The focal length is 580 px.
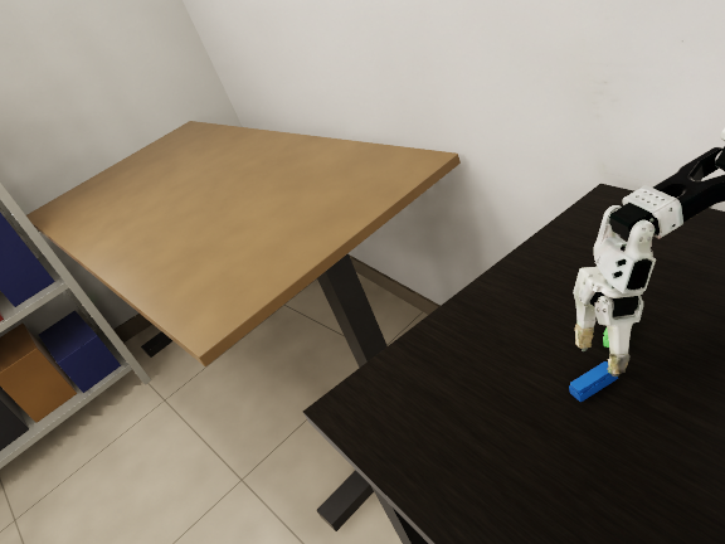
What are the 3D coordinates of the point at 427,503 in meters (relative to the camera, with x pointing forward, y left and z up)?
(0.653, -0.072, -0.258)

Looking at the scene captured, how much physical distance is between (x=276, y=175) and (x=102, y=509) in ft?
3.96

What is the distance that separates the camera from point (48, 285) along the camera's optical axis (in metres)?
2.07

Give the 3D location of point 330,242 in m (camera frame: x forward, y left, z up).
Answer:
(1.237, 0.068, 0.063)

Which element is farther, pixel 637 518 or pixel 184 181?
pixel 184 181

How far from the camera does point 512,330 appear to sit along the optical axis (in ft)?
2.70

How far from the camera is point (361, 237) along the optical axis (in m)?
1.24

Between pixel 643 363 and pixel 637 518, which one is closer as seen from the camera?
pixel 637 518

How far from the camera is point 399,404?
30.80 inches

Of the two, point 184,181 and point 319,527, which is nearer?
point 319,527

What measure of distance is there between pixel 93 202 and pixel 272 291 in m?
1.17

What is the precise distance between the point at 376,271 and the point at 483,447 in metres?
1.61

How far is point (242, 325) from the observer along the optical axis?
110.4 cm

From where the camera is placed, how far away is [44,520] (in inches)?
75.20

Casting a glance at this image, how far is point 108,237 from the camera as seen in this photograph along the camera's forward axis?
169.4cm

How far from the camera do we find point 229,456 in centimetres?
186.5

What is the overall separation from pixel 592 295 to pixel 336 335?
1.59m
